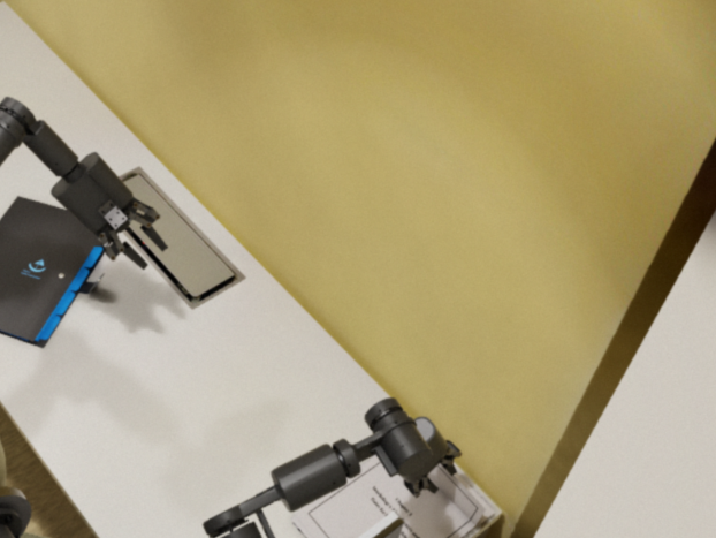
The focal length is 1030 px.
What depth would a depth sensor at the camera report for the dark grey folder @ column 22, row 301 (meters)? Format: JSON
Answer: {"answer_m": 2.05}
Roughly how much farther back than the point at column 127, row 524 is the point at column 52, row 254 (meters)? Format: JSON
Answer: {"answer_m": 0.34}
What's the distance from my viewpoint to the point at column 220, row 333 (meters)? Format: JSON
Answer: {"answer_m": 2.07}
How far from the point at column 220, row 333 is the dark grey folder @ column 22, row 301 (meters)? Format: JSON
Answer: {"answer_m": 0.40}
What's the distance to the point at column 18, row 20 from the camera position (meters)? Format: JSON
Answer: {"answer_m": 2.61}
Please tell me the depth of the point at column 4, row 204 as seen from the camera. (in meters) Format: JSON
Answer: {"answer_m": 2.22}
